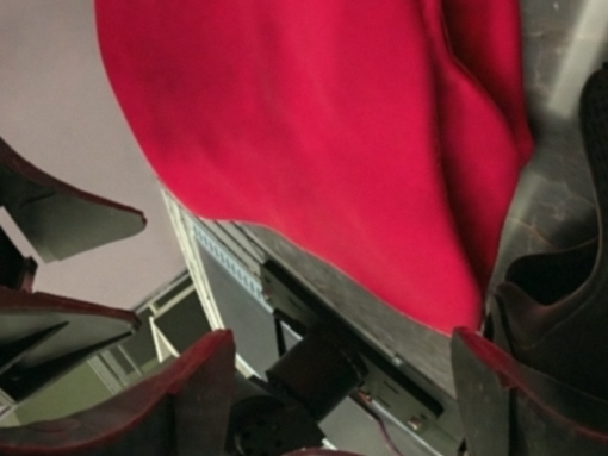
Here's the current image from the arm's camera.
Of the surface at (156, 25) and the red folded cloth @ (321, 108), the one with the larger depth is the surface at (156, 25).
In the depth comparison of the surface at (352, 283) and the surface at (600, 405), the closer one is the surface at (600, 405).
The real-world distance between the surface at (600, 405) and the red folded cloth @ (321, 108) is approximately fifteen centimetres.
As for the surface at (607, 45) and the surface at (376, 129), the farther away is the surface at (376, 129).
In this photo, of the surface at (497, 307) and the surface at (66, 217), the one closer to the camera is the surface at (497, 307).
